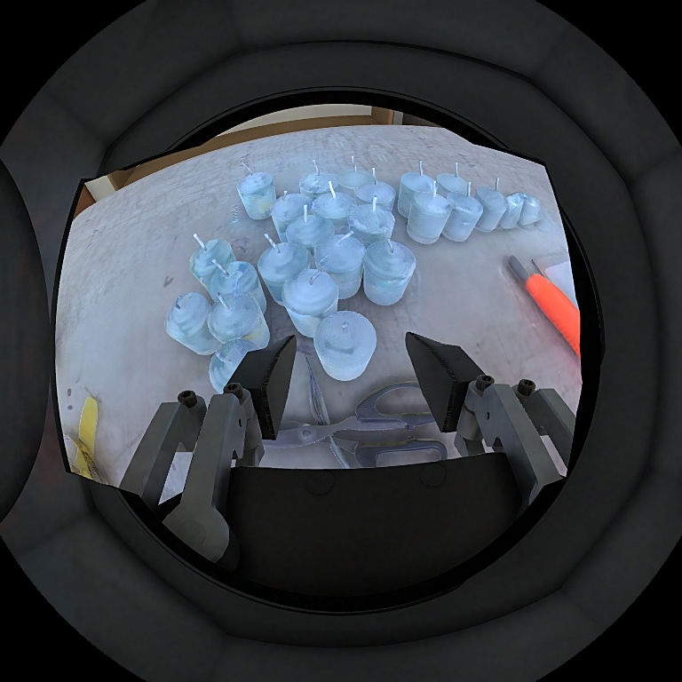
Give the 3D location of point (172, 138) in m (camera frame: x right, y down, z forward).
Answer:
(-0.010, -0.012, 0.010)

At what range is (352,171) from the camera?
0.721 ft

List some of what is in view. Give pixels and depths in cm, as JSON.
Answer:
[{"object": "blue candle", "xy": [344, 347], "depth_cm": 15.5}]

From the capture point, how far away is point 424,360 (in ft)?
0.337

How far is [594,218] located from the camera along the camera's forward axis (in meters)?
0.010

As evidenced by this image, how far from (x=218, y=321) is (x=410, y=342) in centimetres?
12.1

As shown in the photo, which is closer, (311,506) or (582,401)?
(582,401)

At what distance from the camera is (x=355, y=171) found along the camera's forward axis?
0.219 m

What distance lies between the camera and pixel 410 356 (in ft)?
0.405

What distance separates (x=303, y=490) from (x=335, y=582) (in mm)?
17

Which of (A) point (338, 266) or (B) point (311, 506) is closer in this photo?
(B) point (311, 506)

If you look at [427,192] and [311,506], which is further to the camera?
[427,192]

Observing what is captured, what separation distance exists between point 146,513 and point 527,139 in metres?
0.032

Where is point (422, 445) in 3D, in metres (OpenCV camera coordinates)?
(0.054, 0.069, 0.165)

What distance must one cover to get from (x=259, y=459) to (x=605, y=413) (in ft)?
0.269

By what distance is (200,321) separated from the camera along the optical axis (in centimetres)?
16.7

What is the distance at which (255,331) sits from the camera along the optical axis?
171mm

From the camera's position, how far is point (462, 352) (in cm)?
9.2
